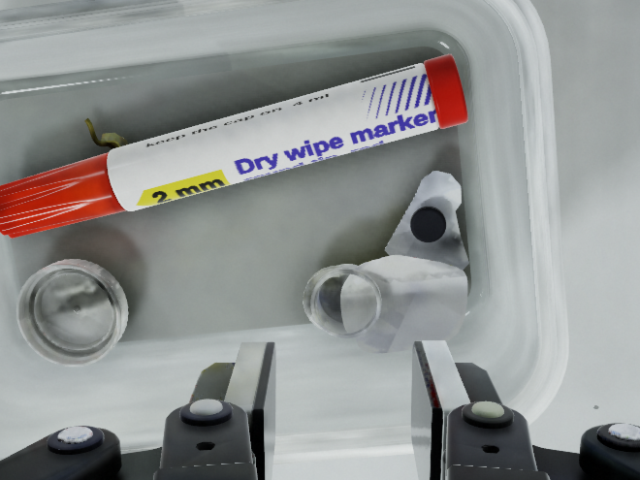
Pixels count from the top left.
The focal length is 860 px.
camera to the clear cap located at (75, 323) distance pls 26.3 centimeters
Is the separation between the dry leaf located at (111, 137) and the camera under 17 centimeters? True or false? false
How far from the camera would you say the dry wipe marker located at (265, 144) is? 23.0 centimeters
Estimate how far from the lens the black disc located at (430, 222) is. 24.0 centimeters
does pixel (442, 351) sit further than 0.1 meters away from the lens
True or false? true
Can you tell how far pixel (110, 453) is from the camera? 11.6 centimeters
